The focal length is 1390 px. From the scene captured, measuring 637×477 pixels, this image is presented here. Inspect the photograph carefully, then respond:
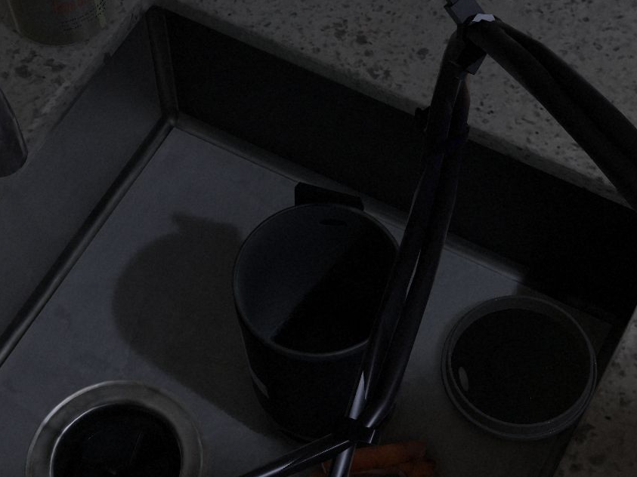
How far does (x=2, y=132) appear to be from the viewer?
1.933 ft

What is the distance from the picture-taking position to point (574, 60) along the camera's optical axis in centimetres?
92.2

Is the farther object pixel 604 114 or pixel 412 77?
pixel 412 77

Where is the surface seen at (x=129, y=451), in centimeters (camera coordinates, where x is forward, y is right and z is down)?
(98.5, -13.4, 15.2)

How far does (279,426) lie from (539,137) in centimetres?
25.9

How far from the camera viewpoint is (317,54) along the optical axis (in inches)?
36.58

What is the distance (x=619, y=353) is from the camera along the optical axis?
2.666ft

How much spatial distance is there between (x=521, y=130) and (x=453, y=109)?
0.577m

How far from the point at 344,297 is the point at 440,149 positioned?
618mm

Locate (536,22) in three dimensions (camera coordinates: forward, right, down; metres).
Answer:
(0.938, 0.148, -0.147)

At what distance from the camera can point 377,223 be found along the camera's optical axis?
0.834 m

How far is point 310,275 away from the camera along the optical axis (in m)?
0.920

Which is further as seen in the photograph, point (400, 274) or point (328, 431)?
point (328, 431)

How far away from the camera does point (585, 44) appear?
92.8 centimetres

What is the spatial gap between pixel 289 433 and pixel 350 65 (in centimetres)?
25.4

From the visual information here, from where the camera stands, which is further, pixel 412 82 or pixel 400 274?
pixel 412 82

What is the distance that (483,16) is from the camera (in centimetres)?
26.6
